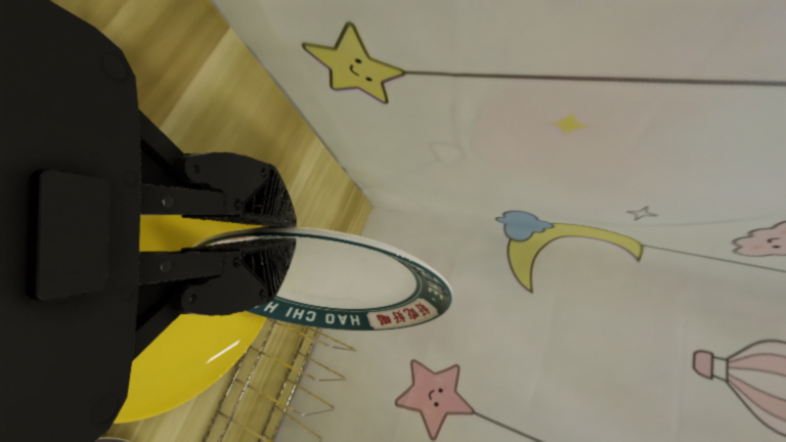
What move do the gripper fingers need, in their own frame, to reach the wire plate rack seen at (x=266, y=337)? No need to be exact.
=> Left: 11 cm, down: 12 cm, forward: 17 cm.
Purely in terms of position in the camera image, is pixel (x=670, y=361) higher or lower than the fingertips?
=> Lower.
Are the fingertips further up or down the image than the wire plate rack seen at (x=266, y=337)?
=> Up.
